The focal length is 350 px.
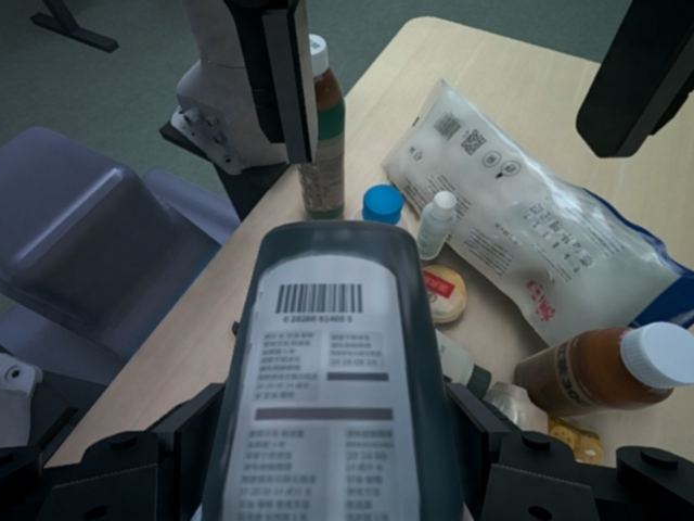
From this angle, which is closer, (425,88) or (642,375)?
(642,375)

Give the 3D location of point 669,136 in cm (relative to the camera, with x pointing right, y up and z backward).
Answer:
(49.9, 19.2, -53.8)

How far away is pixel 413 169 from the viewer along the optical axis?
457 mm

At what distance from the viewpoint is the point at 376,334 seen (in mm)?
98

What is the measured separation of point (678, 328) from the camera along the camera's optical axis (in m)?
0.22

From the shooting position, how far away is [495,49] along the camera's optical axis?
64.2 cm

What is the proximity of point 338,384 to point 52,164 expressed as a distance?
580 millimetres

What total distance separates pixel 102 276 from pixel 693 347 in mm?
640

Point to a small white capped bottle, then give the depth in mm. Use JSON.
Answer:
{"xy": [435, 230], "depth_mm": 375}

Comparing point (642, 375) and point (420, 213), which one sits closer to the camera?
point (642, 375)

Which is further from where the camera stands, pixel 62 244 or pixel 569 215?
pixel 62 244

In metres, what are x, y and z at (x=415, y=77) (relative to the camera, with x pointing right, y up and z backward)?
(0.120, 0.318, -0.606)

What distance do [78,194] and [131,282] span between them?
0.16 meters

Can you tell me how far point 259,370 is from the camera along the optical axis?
93mm

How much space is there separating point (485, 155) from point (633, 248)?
16.6cm

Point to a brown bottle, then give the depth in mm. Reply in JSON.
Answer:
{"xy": [562, 376], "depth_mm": 280}

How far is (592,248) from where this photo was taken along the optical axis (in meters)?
0.32

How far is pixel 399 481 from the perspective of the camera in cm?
7.8

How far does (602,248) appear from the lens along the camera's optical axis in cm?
31.1
